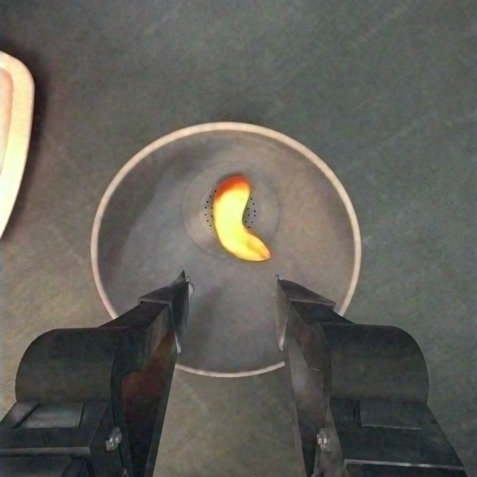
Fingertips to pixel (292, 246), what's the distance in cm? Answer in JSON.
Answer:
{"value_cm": 10.0}
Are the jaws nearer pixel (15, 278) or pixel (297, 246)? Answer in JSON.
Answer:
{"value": "pixel (297, 246)"}
